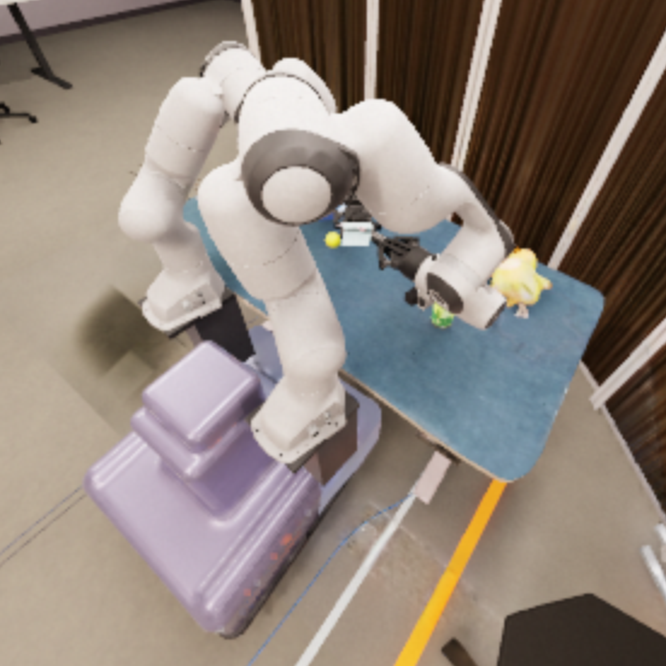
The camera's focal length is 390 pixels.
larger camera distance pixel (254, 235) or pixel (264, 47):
pixel (264, 47)
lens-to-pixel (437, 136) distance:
161.8 cm
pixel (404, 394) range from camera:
98.5 cm
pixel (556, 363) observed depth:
100.4 cm
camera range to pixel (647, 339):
131.1 cm
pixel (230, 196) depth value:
44.3 cm
